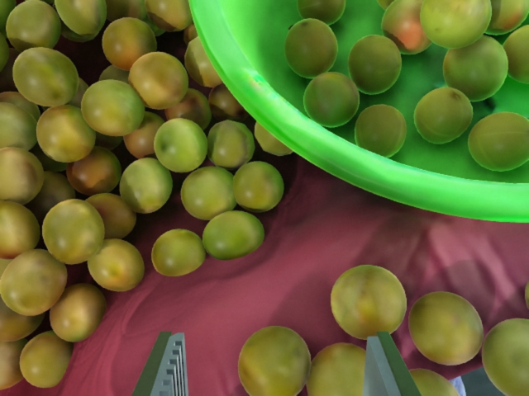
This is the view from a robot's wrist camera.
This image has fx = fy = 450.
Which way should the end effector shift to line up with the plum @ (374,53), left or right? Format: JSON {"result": "right"}
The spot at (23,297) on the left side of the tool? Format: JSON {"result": true}
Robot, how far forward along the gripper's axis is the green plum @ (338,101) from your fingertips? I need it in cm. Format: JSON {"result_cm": 14.0}
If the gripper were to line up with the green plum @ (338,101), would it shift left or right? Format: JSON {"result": "right"}
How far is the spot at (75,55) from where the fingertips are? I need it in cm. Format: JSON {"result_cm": 29.2}
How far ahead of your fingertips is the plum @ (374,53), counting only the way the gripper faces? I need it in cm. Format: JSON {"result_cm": 15.0}
